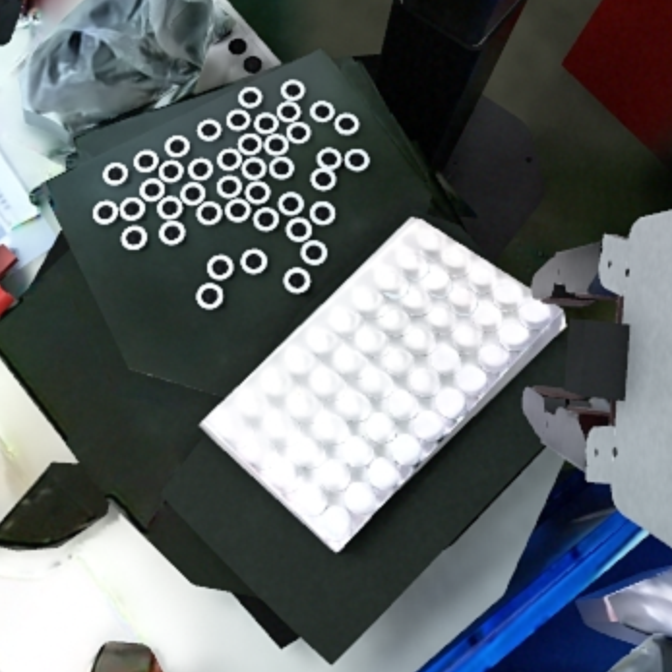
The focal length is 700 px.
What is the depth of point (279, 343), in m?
0.69
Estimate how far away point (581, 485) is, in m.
0.91
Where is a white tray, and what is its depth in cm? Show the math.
Pixel: (357, 427)
Endpoints: (267, 489), (493, 265)
Size in the image = sqrt((493 - 267)^2 + (489 - 265)^2) = 318 px
Actual size: about 29.5 cm
Depth = focal length * actual size / size in the image = 700 * 29.5 / 318 = 64.9 cm
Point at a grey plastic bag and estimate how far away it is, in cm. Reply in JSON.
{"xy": [88, 84], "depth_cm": 80.1}
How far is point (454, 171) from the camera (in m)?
1.43
